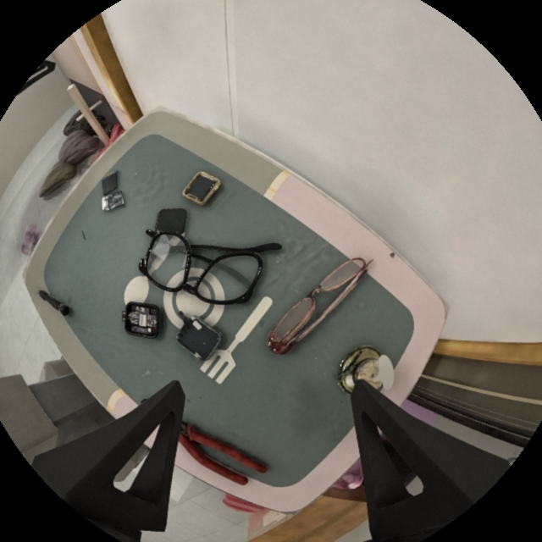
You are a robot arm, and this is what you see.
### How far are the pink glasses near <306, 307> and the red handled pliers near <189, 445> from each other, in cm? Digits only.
21.7

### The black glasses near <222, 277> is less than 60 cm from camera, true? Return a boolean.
true

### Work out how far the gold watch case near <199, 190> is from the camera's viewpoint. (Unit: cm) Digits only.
24.2

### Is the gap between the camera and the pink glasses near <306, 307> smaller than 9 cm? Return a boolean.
false

